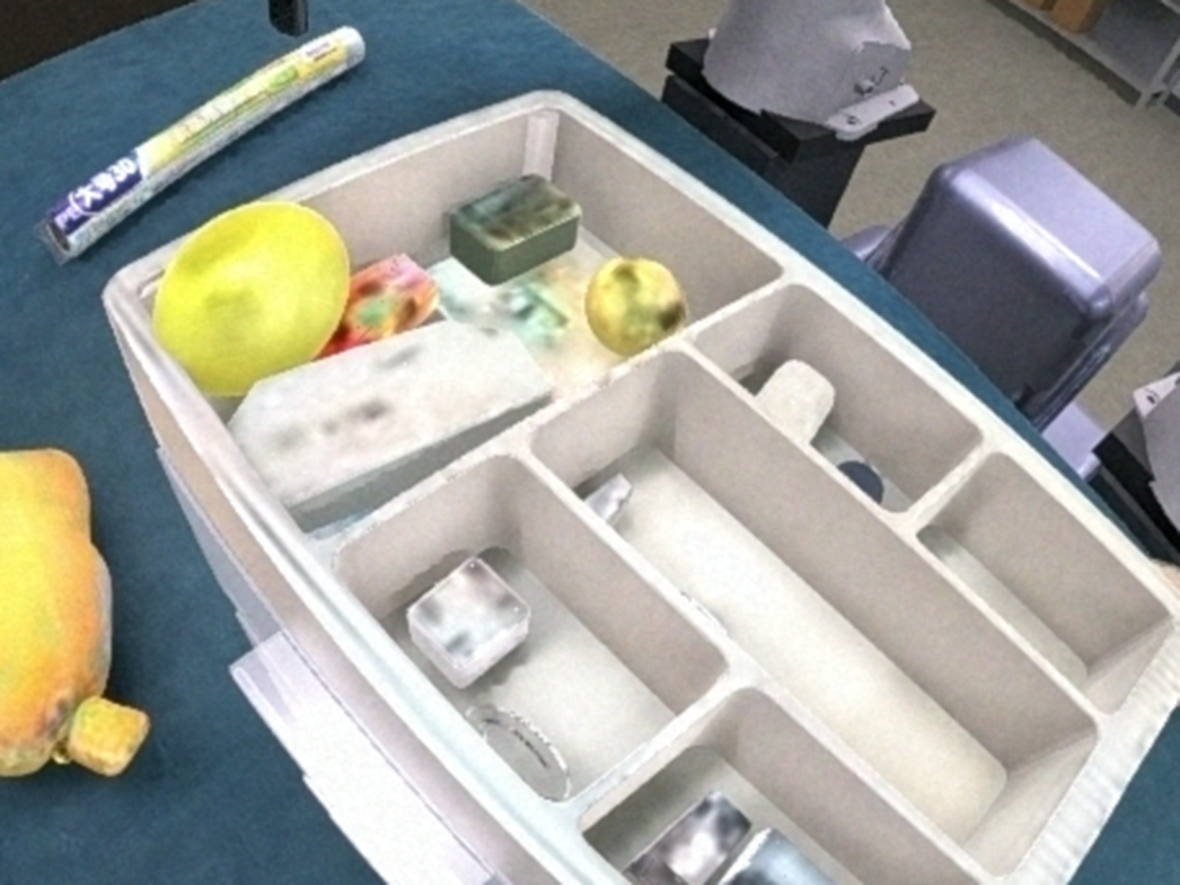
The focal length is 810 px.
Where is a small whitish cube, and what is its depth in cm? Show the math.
Location: (446, 632)
Edge pixels: (429, 658), (507, 586)
Apparent span = √((507 − 429)² + (658 − 586)²) = 106 px
True span ≈ 1.9 cm
Depth = focal length × true span / apparent span = 810 × 1.9 / 106 = 14.5 cm
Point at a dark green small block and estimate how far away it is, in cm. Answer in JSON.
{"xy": [524, 244], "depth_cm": 18.3}
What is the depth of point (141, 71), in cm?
53.3
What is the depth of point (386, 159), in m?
0.163
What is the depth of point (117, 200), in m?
0.423
